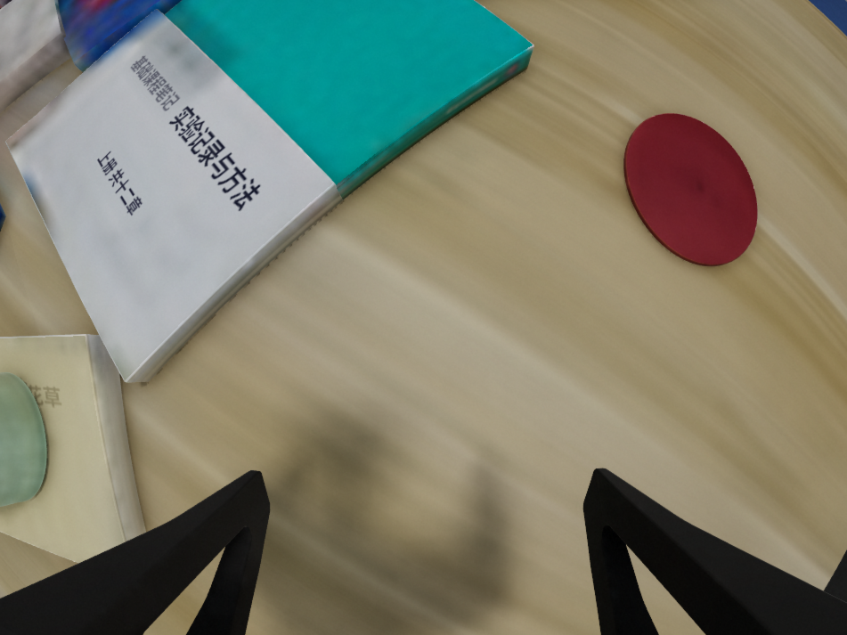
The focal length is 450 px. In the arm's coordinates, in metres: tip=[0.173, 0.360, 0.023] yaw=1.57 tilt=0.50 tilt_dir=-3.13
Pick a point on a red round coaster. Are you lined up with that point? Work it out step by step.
Red round coaster: at (704, 219)
Spot straight below the gripper: (428, 434)
Error right in the picture ~ 0.148 m
Error up in the picture ~ 0.113 m
Picture right, in the arm's axes = (cos(yaw), sin(yaw)) = (cos(1.57), sin(1.57)) = (0.001, 1.000)
Picture up, in the arm's axes = (-sin(yaw), cos(yaw)) = (-1.000, 0.001)
Move = error right * picture right + error up * picture up = 0.148 * (0.001, 1.000) + 0.113 * (-1.000, 0.001) = (-0.113, 0.148) m
New position = tip + move = (0.173, 0.360) + (-0.113, 0.148) = (0.060, 0.508) m
Length of the move = sqrt((-0.113)**2 + 0.148**2) = 0.186 m
Lined up (within 0.02 m)? 0.186 >= 0.02, so no
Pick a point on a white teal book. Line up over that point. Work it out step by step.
White teal book: at (132, 218)
Spot straight below the gripper: (428, 434)
Error right in the picture ~ -0.155 m
Error up in the picture ~ 0.106 m
Picture right, in the arm's axes = (cos(yaw), sin(yaw)) = (cos(1.57), sin(1.57)) = (0.001, 1.000)
Picture up, in the arm's axes = (-sin(yaw), cos(yaw)) = (-1.000, 0.001)
Move = error right * picture right + error up * picture up = -0.155 * (0.001, 1.000) + 0.106 * (-1.000, 0.001) = (-0.106, -0.155) m
New position = tip + move = (0.173, 0.360) + (-0.106, -0.155) = (0.067, 0.205) m
Length of the move = sqrt((-0.106)**2 + (-0.155)**2) = 0.188 m
Lined up to begin with (within 0.02 m)? 0.188 >= 0.02, so no
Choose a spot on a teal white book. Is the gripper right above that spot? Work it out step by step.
Teal white book: at (331, 52)
Spot straight below the gripper: (428, 434)
Error right in the picture ~ -0.052 m
Error up in the picture ~ 0.192 m
Picture right, in the arm's axes = (cos(yaw), sin(yaw)) = (cos(1.57), sin(1.57)) = (0.001, 1.000)
Picture up, in the arm's axes = (-sin(yaw), cos(yaw)) = (-1.000, 0.001)
Move = error right * picture right + error up * picture up = -0.052 * (0.001, 1.000) + 0.192 * (-1.000, 0.001) = (-0.192, -0.052) m
New position = tip + move = (0.173, 0.360) + (-0.192, -0.052) = (-0.019, 0.308) m
Length of the move = sqrt((-0.192)**2 + (-0.052)**2) = 0.199 m
Lined up (within 0.02 m)? 0.199 >= 0.02, so no
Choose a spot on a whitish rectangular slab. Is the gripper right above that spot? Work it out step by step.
Whitish rectangular slab: at (30, 43)
Spot straight below the gripper: (428, 434)
Error right in the picture ~ -0.308 m
Error up in the picture ~ 0.279 m
Picture right, in the arm's axes = (cos(yaw), sin(yaw)) = (cos(1.57), sin(1.57)) = (0.001, 1.000)
Picture up, in the arm's axes = (-sin(yaw), cos(yaw)) = (-1.000, 0.001)
Move = error right * picture right + error up * picture up = -0.308 * (0.001, 1.000) + 0.279 * (-1.000, 0.001) = (-0.279, -0.308) m
New position = tip + move = (0.173, 0.360) + (-0.279, -0.308) = (-0.106, 0.052) m
Length of the move = sqrt((-0.279)**2 + (-0.308)**2) = 0.416 m
Lined up (within 0.02 m)? 0.416 >= 0.02, so no
